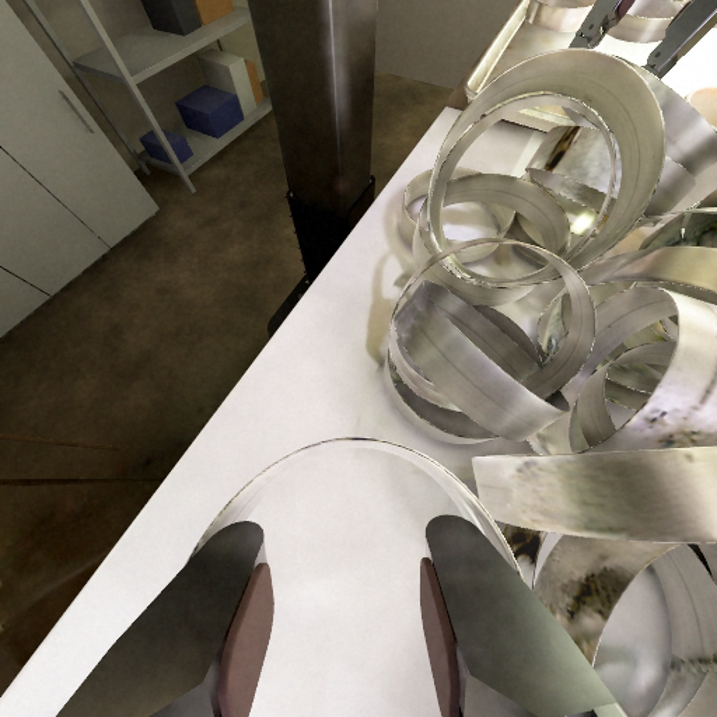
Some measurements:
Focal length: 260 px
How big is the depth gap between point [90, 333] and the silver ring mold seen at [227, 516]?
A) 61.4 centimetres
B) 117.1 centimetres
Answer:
B)
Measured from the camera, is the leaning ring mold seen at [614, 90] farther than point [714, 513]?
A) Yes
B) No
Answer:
A)
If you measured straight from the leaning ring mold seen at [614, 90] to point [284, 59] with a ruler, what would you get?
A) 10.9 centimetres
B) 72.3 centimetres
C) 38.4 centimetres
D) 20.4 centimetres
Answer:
C)
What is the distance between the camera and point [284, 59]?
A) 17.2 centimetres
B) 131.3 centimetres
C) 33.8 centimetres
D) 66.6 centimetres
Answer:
C)
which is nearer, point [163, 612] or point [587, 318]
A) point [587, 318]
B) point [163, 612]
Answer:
B)
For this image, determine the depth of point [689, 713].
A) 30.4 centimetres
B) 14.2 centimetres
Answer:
B)
